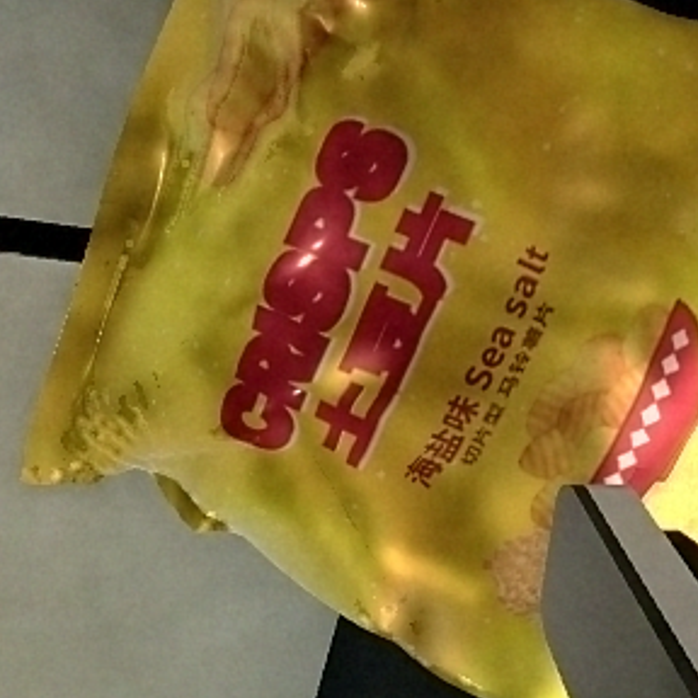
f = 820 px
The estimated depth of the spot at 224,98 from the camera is 19.1 centimetres.
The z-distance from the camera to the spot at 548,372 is 17.4 centimetres.
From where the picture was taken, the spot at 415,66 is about 17.4 centimetres away.
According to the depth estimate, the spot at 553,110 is 17.5 centimetres from the camera.
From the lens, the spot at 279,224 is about 17.9 centimetres away.
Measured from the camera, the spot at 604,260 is 17.4 centimetres away.
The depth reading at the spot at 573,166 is 17.5 centimetres.
